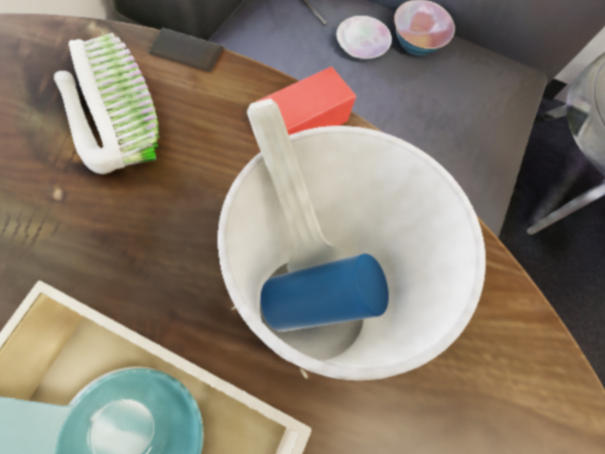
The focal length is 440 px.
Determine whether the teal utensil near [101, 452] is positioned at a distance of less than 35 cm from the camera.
yes
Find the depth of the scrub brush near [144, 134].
Along the camera's viewing axis, the scrub brush near [144, 134] is 27 cm out.
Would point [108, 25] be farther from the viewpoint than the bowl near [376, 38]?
no
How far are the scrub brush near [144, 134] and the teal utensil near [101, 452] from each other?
distance from the scrub brush near [144, 134] to the teal utensil near [101, 452] is roughly 18 cm
